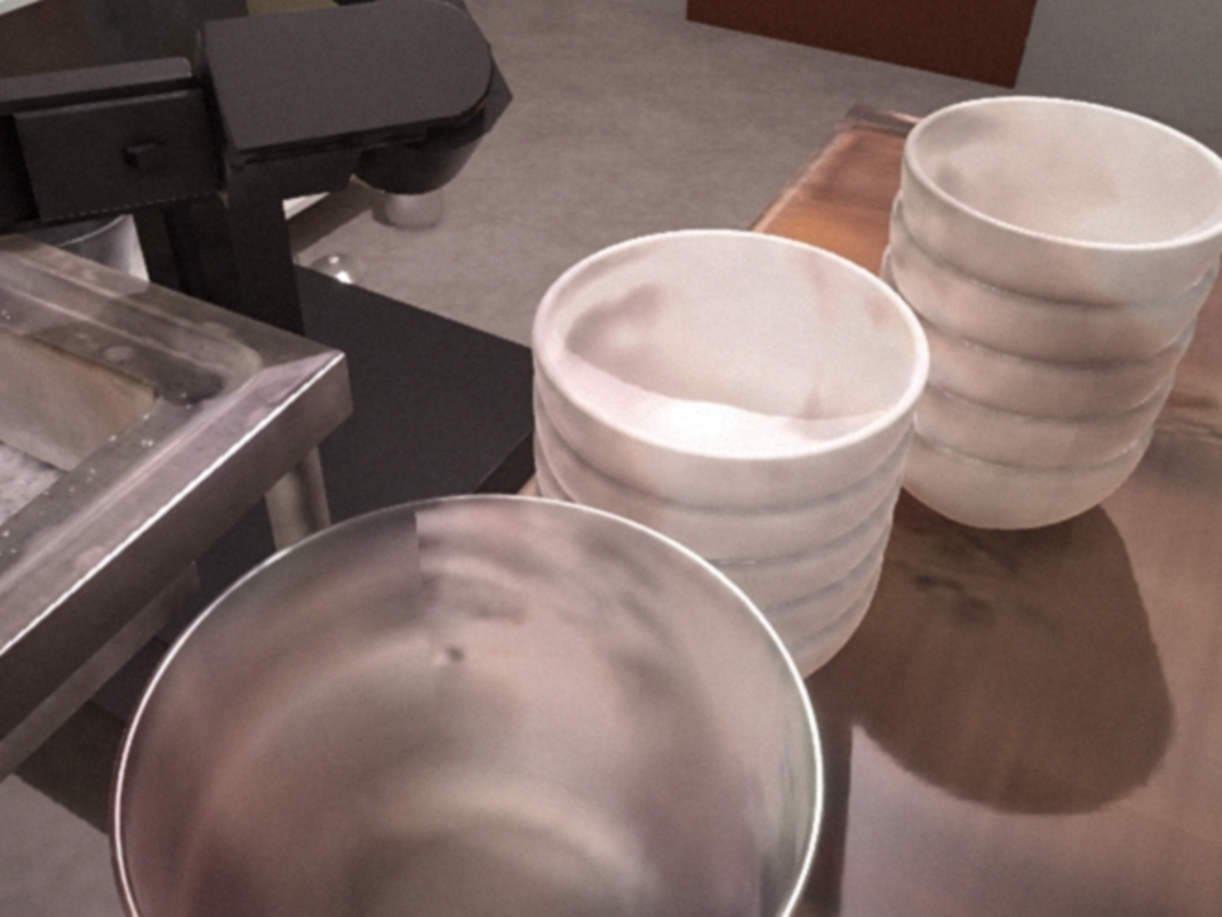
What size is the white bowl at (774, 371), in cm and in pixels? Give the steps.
True span ≈ 11.1 cm
Edge pixels: (533, 356), (925, 381)
Span in the image = √((925 - 533)² + (381 - 356)²) = 393 px
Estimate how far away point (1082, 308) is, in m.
0.380
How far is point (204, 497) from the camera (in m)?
0.634
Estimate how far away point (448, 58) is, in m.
0.706
